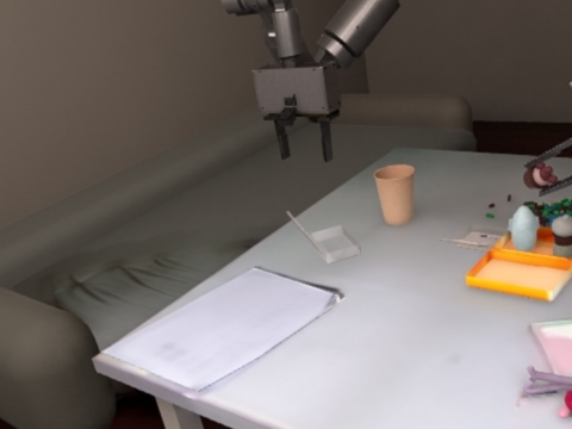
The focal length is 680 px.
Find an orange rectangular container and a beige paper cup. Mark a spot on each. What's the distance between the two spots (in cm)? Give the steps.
Orange rectangular container: pixel (553, 273), depth ≈ 100.3 cm
Beige paper cup: pixel (395, 207), depth ≈ 123.7 cm
Gap in the image plane ≈ 22.3 cm
Depth gap = 123.7 - 100.3 = 23.4 cm
Total distance = √(gap in the image plane² + depth gap²) = √(22.3² + 23.4²) = 32.3 cm
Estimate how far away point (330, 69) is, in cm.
120.6
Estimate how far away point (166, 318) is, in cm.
111.2
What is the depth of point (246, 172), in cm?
275.8
